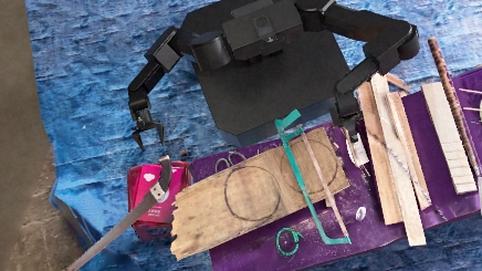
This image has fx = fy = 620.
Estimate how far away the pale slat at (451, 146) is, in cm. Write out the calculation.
True span ≈ 39.9 cm
Edges: (430, 84), (467, 192)
Span in the image = sqrt((467 - 430)^2 + (192 - 84)^2) = 114 px
Distance from the camera = focal length * true span / span in the image = 620 * 39.9 / 114 = 217.0 cm
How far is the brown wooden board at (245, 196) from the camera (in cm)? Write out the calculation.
True span ≈ 44.3 cm
Edges: (172, 228), (295, 175)
Span in the image = sqrt((295 - 172)^2 + (228 - 175)^2) = 134 px
Distance from the camera = focal length * true span / span in the image = 620 * 44.3 / 134 = 205.0 cm
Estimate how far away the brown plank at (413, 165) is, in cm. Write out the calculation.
True span ≈ 42.6 cm
Edges: (392, 91), (425, 207)
Span in the image = sqrt((425 - 392)^2 + (207 - 91)^2) = 121 px
Distance from the camera = focal length * true span / span in the image = 620 * 42.6 / 121 = 218.3 cm
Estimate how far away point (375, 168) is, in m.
2.16
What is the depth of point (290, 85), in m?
2.60
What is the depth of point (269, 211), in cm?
207.0
